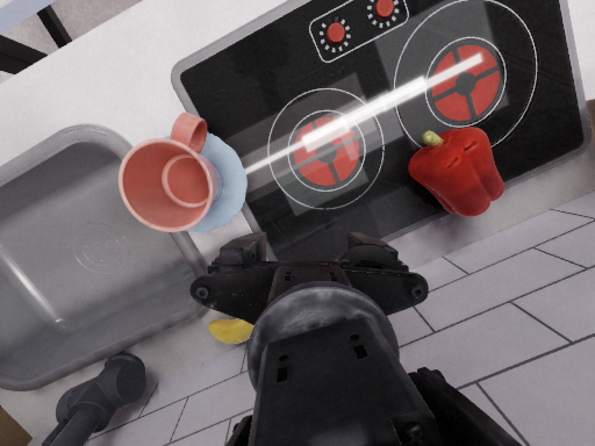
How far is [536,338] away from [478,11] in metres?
0.21

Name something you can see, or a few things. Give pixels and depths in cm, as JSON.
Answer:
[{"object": "red cup", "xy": [155, 173], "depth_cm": 18.9}, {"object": "red bell pepper", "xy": [453, 181], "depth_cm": 16.9}]

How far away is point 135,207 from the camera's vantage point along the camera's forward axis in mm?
169

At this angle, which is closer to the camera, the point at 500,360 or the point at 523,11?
the point at 500,360

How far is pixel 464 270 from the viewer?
0.21 meters

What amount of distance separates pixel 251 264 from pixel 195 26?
17.4 centimetres

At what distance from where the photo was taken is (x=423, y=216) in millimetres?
220

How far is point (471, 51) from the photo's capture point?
0.19m

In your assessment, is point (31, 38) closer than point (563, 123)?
No

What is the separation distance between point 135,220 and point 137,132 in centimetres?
11.5

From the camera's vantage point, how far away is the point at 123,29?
0.18 metres

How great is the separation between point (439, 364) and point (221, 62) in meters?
0.24

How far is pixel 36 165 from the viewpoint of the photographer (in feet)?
0.66

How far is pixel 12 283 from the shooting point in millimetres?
282

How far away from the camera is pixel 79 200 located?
27.2cm

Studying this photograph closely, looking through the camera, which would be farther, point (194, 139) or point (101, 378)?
point (101, 378)

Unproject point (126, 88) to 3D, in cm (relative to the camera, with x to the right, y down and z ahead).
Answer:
(-12.6, -9.9, 19.2)

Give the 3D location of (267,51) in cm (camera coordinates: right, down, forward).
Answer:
(-2.1, -12.2, 18.5)
